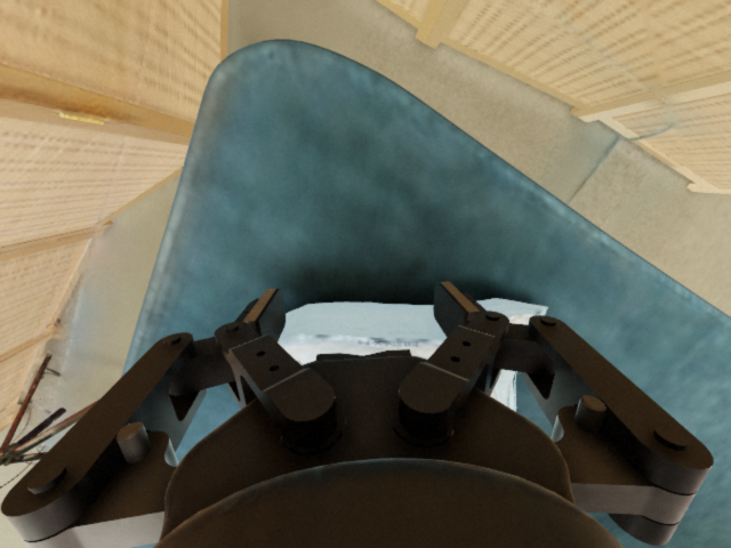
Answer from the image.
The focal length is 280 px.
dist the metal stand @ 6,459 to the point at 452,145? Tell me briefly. The real-world distance between the metal stand @ 6,459 and the point at 452,145 is approximately 1535mm.
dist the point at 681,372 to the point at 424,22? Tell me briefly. The real-world distance between the point at 681,372 and the point at 424,22 is approximately 821mm.
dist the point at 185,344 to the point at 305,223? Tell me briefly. The real-world distance between the point at 185,344 and the point at 305,223 is approximately 94mm.
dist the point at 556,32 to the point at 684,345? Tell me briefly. The real-world distance between the point at 556,32 and the point at 684,345 is approximately 628mm.
